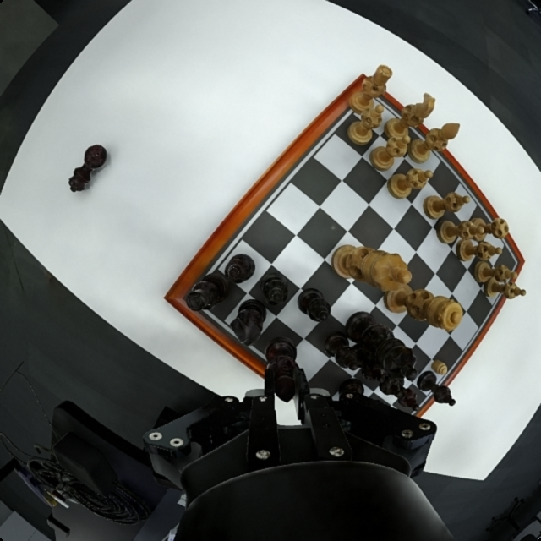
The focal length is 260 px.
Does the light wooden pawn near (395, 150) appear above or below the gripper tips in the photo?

above

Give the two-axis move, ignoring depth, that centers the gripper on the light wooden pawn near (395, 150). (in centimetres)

11.0 to the right / 19.7 up

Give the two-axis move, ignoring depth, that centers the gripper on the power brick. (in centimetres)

24.0 to the left / 18.4 down

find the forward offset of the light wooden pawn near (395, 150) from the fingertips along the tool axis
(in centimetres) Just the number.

3.6

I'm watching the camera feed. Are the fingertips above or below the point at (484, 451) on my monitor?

above

